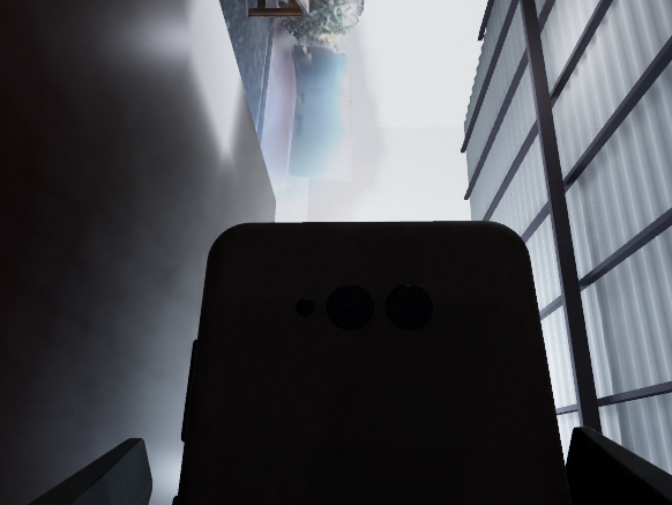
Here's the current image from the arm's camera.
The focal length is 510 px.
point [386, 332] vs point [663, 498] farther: Point [386, 332]
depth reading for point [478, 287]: 115 millimeters
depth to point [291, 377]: 108 millimeters
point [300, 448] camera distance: 102 millimeters
